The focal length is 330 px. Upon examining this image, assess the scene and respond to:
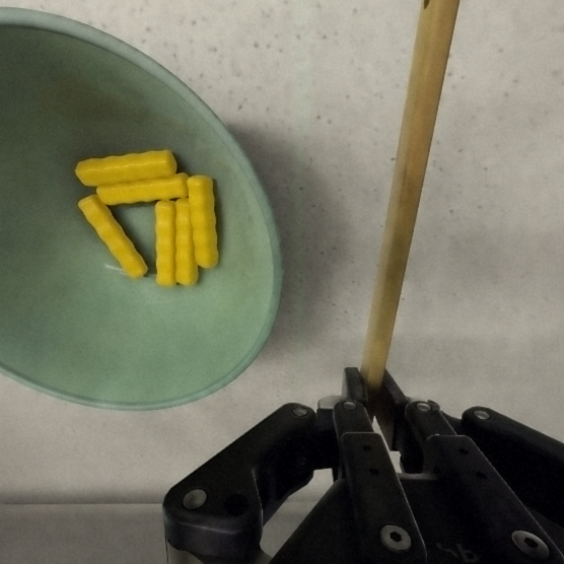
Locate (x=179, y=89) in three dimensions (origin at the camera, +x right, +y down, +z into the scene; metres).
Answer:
(-0.032, -0.060, 0.113)

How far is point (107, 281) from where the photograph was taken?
0.725 ft

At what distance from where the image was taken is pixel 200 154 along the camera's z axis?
0.600 ft

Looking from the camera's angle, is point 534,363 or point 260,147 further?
point 534,363

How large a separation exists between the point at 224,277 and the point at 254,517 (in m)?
0.155

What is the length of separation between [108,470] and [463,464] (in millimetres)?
380

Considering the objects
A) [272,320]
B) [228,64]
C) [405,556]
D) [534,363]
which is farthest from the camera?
[534,363]

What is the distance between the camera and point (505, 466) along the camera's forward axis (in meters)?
0.107

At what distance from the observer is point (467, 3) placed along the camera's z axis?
172 millimetres

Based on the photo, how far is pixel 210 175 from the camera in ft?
0.629

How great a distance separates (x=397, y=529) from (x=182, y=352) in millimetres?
162

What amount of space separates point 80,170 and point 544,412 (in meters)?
0.400

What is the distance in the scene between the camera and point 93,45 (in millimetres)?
111

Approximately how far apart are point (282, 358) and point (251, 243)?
119mm

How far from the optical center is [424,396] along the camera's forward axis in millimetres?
281

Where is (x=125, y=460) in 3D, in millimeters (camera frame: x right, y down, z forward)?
(-161, 186, 332)

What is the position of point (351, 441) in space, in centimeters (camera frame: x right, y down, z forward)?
(2.0, 4.6, 9.0)

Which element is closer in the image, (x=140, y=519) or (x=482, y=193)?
(x=482, y=193)

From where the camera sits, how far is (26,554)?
1.090 ft

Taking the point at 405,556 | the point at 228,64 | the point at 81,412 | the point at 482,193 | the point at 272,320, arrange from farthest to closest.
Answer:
1. the point at 81,412
2. the point at 482,193
3. the point at 228,64
4. the point at 272,320
5. the point at 405,556

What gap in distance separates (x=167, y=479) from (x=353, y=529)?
34.8cm

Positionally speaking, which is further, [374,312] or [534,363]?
[534,363]

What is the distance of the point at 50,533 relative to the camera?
35.0 centimetres
